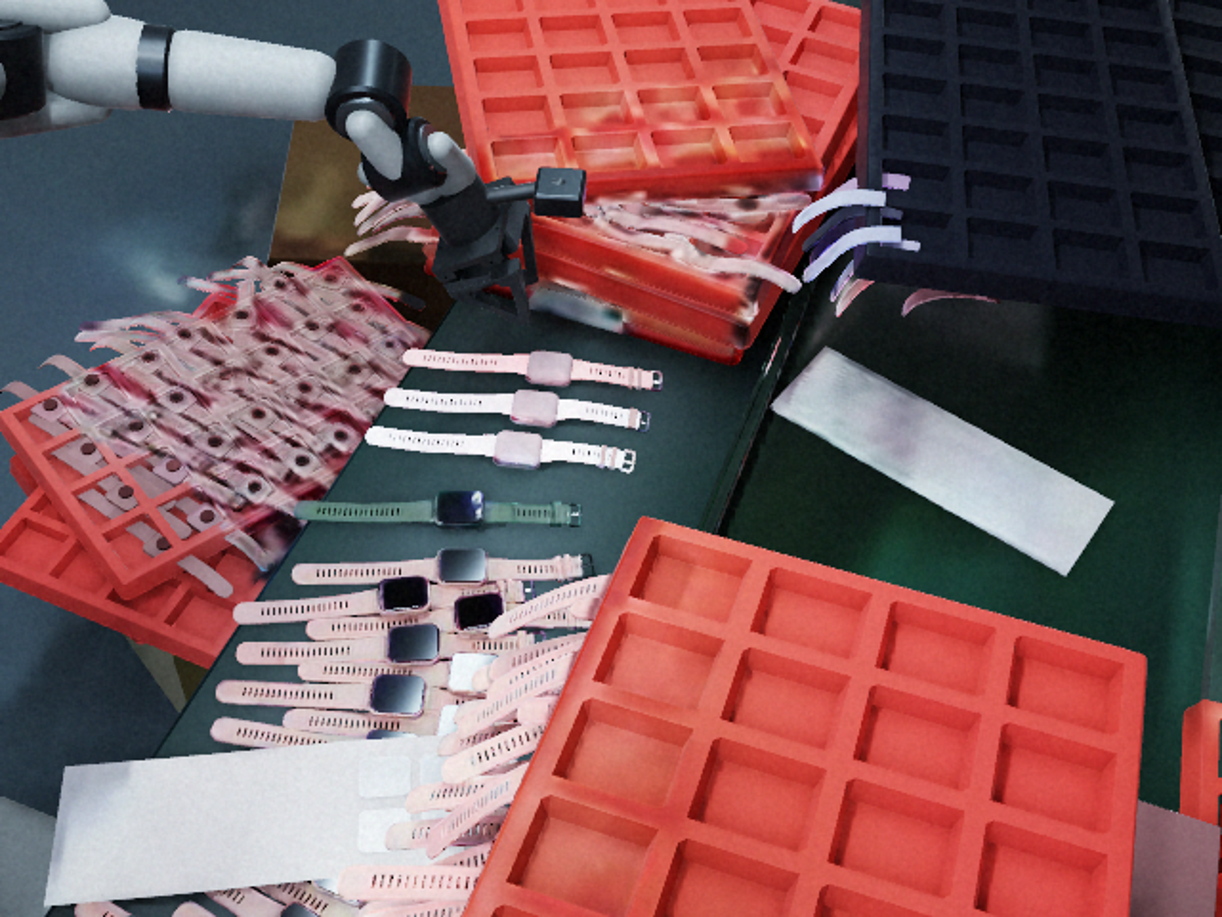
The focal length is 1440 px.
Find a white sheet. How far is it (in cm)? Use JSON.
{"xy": [934, 442], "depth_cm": 136.0}
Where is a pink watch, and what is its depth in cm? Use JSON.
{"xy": [493, 606], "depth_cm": 118.8}
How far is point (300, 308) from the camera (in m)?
1.964
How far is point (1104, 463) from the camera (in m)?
1.360
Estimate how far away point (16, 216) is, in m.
2.624
